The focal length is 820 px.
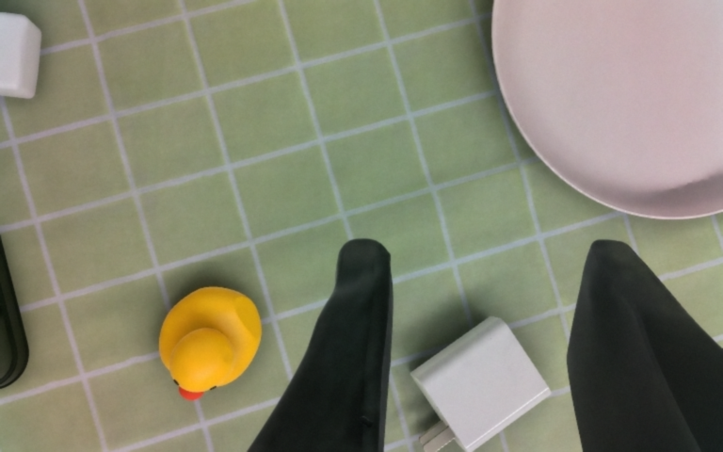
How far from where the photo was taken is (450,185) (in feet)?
1.379

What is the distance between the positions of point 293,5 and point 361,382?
35.9 centimetres

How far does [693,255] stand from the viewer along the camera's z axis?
0.436 meters

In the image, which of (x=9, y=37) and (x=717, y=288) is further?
(x=717, y=288)

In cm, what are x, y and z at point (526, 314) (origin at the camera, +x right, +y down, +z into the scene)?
(8.5, 4.6, 42.5)

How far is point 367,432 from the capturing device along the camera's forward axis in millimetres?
76

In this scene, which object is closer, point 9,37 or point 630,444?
point 630,444

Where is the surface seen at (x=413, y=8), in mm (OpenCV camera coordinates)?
(27, -112, 422)

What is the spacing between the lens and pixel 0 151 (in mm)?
395

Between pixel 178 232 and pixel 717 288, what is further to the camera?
pixel 717 288

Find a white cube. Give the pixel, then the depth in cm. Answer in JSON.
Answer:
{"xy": [496, 391], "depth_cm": 39.3}

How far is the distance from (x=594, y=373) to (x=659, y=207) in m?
0.348

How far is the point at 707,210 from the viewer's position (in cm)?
41.6

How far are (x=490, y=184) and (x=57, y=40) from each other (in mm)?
226

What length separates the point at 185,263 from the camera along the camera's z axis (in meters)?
0.406

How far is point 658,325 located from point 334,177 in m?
0.334

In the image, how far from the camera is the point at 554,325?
0.427 meters

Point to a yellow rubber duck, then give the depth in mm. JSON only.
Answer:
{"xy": [197, 334], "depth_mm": 370}

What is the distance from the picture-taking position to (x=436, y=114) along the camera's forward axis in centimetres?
42.2
